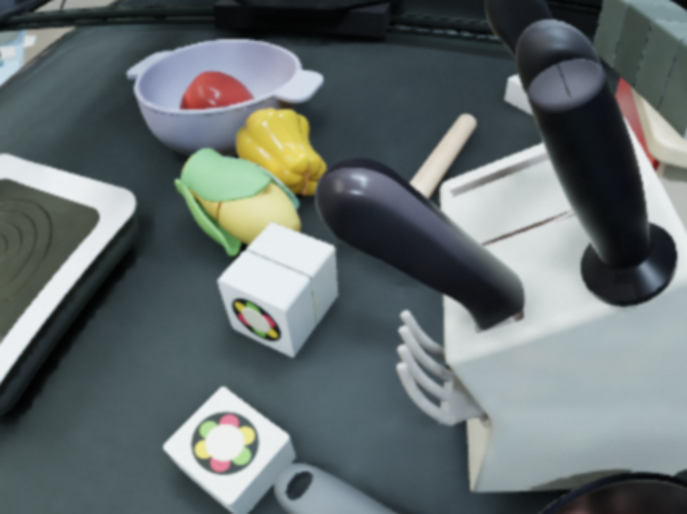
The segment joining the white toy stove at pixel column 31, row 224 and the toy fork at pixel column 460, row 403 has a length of 25.2 cm.
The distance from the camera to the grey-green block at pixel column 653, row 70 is 18.7 cm.
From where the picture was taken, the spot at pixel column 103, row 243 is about 25.3 cm away.
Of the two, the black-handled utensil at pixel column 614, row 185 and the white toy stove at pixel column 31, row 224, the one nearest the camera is the black-handled utensil.
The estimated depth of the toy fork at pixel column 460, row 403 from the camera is 14.2 cm.
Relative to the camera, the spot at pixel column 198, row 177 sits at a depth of 28.3 cm.
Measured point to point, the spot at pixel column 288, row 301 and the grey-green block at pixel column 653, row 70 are 19.0 cm apart.
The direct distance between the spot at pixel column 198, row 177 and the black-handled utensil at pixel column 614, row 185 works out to 24.2 cm.
